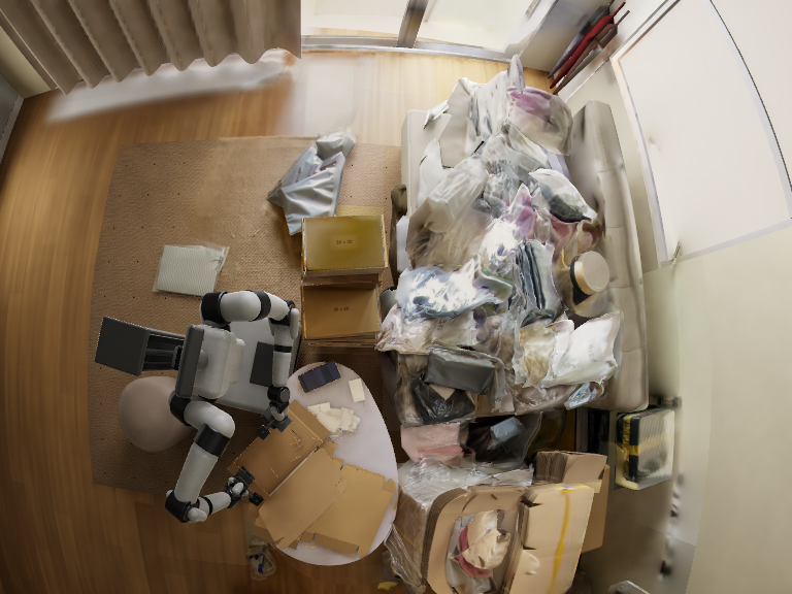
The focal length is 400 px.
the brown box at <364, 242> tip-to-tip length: 0.31 meters
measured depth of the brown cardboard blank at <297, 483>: 1.40 meters
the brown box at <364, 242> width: 0.21 meters
